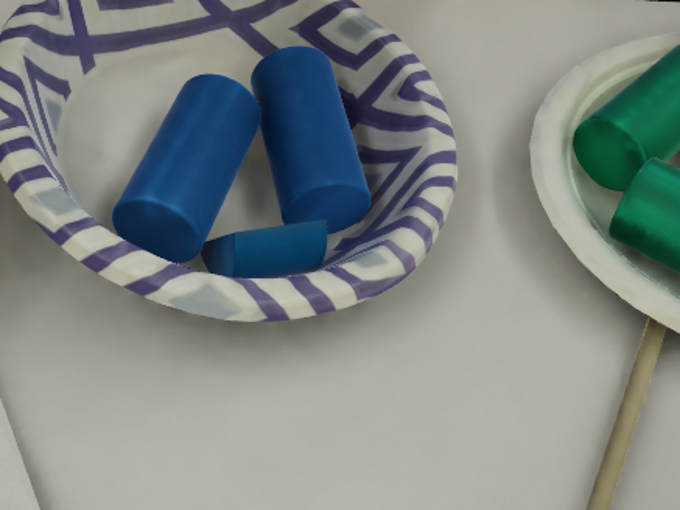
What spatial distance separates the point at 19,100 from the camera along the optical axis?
29.6 cm

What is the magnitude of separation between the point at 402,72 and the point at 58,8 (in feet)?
0.381

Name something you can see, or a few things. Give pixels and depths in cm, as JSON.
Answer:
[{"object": "blue cylinder", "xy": [185, 143], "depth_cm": 31.3}, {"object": "wooden stick", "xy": [652, 347], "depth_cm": 32.0}]

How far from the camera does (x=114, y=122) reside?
34.6cm

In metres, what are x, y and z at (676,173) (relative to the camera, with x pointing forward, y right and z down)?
(0.328, 0.104, -0.026)

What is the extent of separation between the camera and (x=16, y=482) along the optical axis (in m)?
0.280

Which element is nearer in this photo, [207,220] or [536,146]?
[207,220]

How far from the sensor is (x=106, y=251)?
0.277m

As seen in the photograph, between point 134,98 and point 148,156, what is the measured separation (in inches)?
1.98

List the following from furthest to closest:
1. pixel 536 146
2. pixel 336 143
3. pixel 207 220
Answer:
pixel 536 146, pixel 336 143, pixel 207 220

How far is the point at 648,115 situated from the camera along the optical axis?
1.135 feet

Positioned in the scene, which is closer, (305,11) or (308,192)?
(308,192)

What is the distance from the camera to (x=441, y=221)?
12.59 inches

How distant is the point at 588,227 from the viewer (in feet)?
1.093

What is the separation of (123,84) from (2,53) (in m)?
0.058

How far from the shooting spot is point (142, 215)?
0.304m

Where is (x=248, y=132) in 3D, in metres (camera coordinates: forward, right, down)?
(0.333, -0.030, -0.040)
